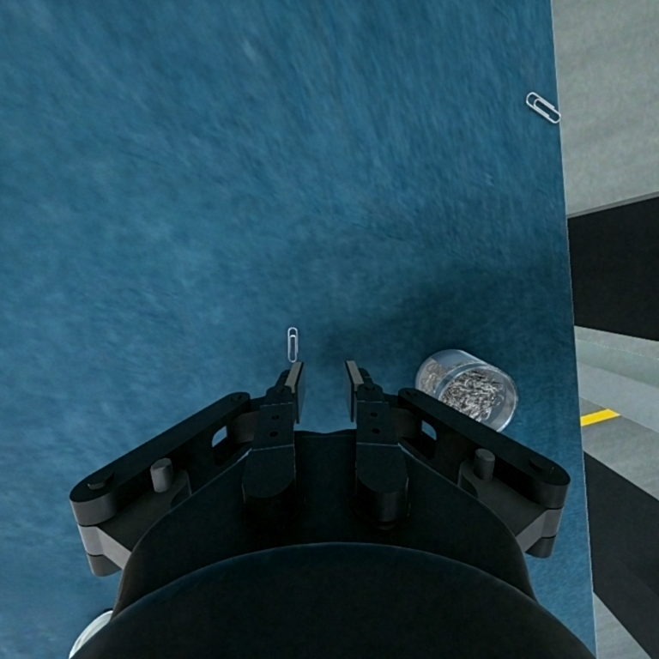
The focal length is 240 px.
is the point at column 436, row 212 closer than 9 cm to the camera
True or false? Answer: False.
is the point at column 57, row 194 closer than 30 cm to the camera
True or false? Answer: True.
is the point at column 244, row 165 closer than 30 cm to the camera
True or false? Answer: True.
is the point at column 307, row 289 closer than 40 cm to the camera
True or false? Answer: True.
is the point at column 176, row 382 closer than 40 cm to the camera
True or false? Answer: True.
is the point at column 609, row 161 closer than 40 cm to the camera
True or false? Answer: False.
